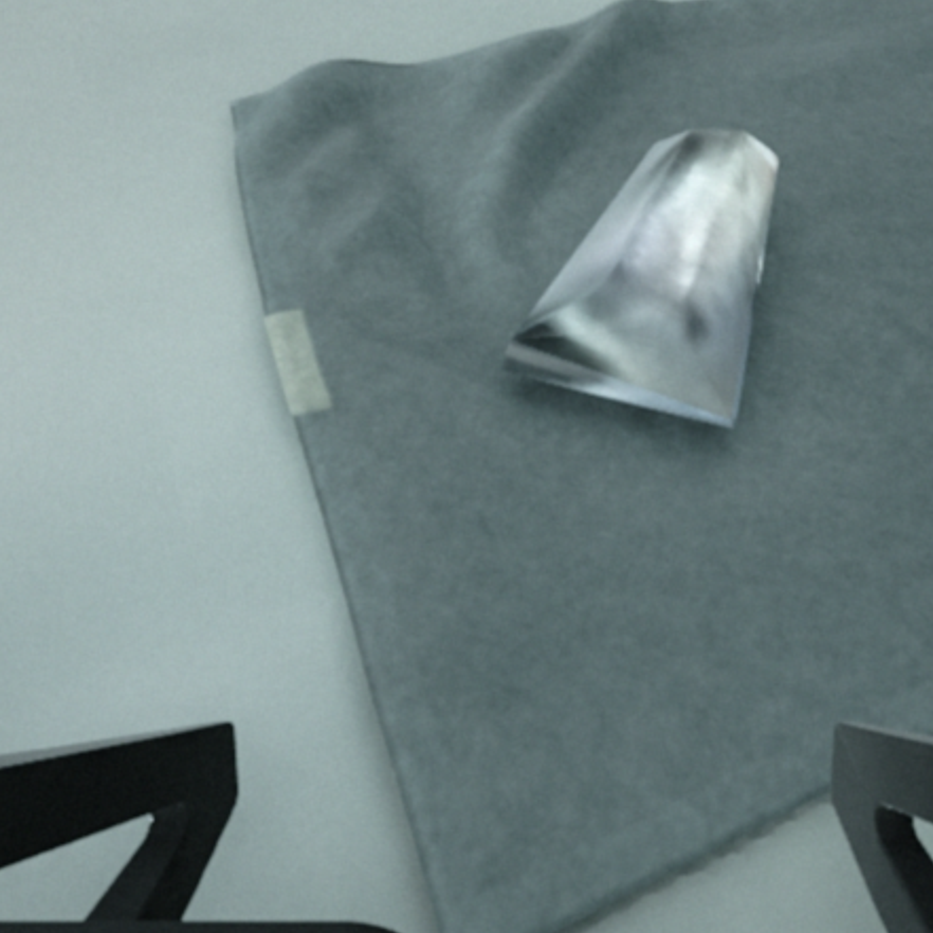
In image terms, is pixel <675, 559> left of the end effector?
No
How far ahead along the tool axis is pixel <675, 559> from the TCP (inches)? A rough figure will do. Answer in a sentence.
To be level with pixel <675, 559>, the gripper must still advance 3 inches.
How much should the claw move across and up or down to aim at pixel <546, 267> (inches)? A rough figure will do. Answer in a sentence.
To point right at pixel <546, 267>, I need to shift 0 inches right and 4 inches up.
What is the depth value of pixel <546, 267> (inches)? A rough figure will do. Answer in a sentence.
As far as I can tell, pixel <546, 267> is 9 inches from the camera.
Camera frame question: should the TCP go up or down to point at pixel <675, 559>? Answer in a sentence.
Per the wrist feed, pointing the jaws at pixel <675, 559> needs a move up.
